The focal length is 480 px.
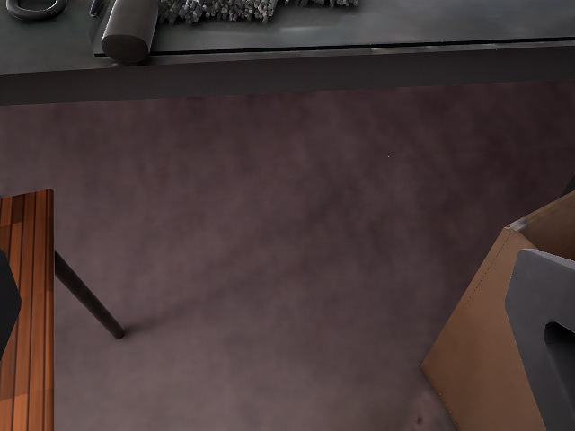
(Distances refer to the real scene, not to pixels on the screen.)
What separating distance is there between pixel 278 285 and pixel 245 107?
0.68 metres

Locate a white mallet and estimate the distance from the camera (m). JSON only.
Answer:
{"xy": [130, 29], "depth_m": 0.400}

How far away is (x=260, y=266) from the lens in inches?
46.78

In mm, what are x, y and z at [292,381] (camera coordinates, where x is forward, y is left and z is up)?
(1008, -10, -348)

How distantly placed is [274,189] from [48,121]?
78.4 centimetres

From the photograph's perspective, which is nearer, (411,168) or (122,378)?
(122,378)

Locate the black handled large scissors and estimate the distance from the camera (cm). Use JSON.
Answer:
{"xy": [39, 16], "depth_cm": 45.9}

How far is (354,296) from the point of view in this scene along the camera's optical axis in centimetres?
113.4

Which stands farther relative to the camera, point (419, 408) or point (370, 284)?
point (370, 284)

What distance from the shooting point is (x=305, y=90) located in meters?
0.52

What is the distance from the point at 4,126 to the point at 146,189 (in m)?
0.57

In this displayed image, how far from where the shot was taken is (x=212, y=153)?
1439 mm

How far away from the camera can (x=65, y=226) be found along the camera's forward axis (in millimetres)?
1267

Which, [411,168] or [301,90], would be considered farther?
[411,168]

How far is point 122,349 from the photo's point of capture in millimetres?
1053

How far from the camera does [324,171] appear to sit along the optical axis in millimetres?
1391

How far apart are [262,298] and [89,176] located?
2.125 feet

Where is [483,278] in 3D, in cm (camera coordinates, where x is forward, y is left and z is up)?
(72.7, -29.7, -9.6)

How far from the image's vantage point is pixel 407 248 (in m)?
1.22
